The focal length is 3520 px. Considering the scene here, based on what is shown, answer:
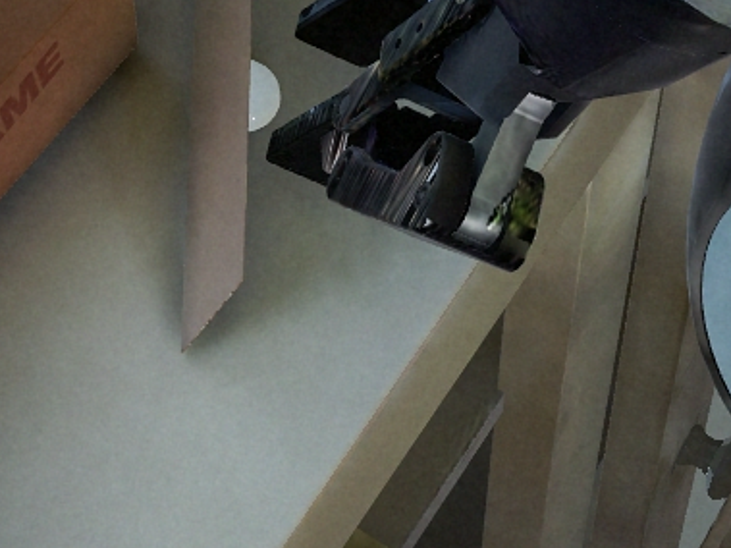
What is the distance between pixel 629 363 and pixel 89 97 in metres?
0.46

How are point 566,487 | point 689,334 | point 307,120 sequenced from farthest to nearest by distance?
point 566,487 > point 689,334 > point 307,120

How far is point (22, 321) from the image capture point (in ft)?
2.88

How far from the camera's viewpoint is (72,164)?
0.90 m

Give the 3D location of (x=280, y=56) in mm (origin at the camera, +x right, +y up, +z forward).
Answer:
(-22, 56, 909)

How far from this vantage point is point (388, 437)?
0.90 m

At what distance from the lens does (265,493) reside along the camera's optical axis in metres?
0.86

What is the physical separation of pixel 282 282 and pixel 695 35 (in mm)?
192

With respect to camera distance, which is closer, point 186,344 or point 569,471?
point 186,344

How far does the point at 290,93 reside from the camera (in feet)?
2.97

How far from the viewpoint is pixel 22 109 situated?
866 mm

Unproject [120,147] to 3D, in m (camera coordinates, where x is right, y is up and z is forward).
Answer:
(-0.062, 0.032, 0.897)

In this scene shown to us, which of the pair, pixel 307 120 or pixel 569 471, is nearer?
pixel 307 120

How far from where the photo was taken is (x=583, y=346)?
1245 mm

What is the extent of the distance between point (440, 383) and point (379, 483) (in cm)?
3.1

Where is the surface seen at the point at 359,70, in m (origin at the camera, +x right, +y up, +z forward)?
(-0.001, 0.052, 0.907)

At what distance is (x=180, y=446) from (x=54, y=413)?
0.03m

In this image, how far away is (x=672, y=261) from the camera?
4.032 ft

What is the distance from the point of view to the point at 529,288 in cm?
119.6

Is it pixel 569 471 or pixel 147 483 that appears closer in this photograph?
pixel 147 483

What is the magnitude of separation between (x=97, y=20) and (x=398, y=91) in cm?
10.7

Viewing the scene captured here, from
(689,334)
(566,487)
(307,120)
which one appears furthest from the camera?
(566,487)

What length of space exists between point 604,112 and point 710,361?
343 mm
